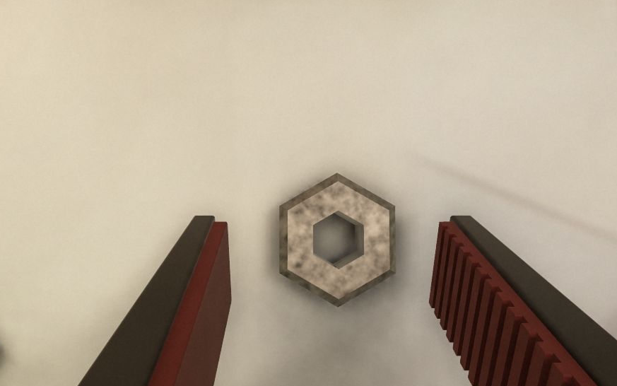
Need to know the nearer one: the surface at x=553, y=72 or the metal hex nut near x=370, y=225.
The metal hex nut near x=370, y=225, it seems.
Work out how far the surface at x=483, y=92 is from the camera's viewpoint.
Roughly 13.4 cm.
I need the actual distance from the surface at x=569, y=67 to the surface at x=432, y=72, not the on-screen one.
It comes to 4.1 cm.
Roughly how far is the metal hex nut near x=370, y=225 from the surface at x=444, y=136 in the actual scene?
Somewhere around 4.0 cm.
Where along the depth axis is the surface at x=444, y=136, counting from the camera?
Estimated at 13.2 cm.
